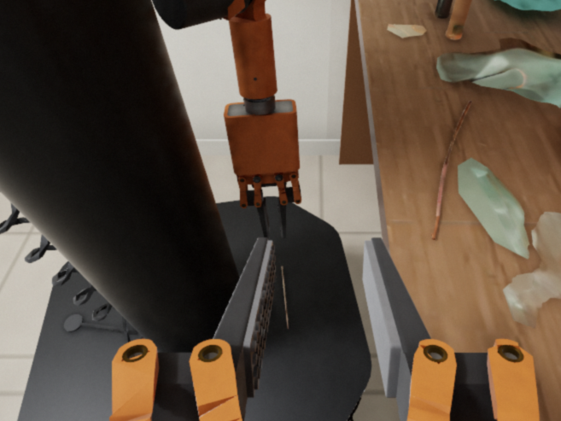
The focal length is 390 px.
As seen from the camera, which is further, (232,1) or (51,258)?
(51,258)

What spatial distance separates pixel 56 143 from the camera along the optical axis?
0.25 m

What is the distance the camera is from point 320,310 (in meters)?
0.65

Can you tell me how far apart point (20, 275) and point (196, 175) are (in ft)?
3.55

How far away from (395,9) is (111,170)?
458 mm

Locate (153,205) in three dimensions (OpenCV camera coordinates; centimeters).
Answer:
(-10.1, -0.5, 32.8)

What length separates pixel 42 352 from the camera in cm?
65.3

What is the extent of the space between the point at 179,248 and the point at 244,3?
0.771ft

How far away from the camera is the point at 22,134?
0.791ft

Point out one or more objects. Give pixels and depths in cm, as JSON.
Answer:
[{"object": "black thread spool", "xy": [442, 8], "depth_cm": 50.3}, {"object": "pale green scrap", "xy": [502, 222], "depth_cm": 30.7}, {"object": "sheer scrap", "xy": [522, 308], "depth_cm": 26.9}]

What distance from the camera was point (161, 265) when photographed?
1.265 ft

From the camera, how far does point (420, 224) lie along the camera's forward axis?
319 millimetres

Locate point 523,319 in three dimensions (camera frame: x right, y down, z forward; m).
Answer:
(0.171, 0.077, 0.264)

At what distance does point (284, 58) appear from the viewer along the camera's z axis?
1.12m

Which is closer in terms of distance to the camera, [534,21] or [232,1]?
[232,1]

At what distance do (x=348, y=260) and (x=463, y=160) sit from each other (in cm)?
81.3

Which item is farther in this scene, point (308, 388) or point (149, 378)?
point (308, 388)

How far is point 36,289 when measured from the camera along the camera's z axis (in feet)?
3.84
